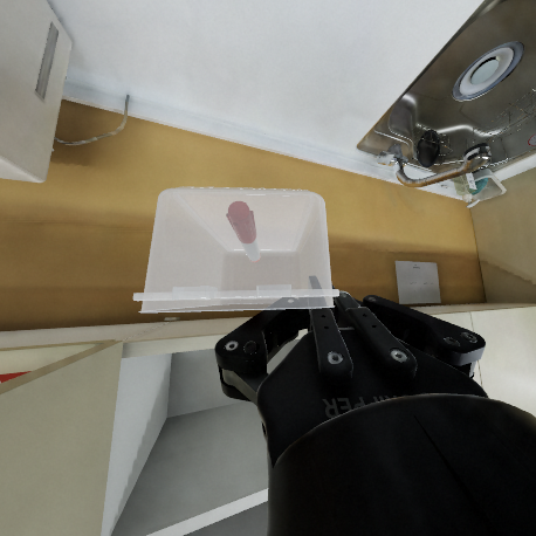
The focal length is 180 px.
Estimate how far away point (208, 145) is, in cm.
64.4
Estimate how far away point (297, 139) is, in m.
0.726
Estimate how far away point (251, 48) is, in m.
0.453
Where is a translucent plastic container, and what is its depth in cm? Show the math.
Pixel: (276, 263)
Endpoints: (149, 249), (328, 249)
Span in the image = 328 - 149 = 179 px
Physical span ≈ 10.3 cm
Depth = focal length · physical span / span in the image = 180 · 10.3 / 179 = 10.4 cm
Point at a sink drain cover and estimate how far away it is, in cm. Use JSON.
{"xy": [492, 63], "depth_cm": 66.8}
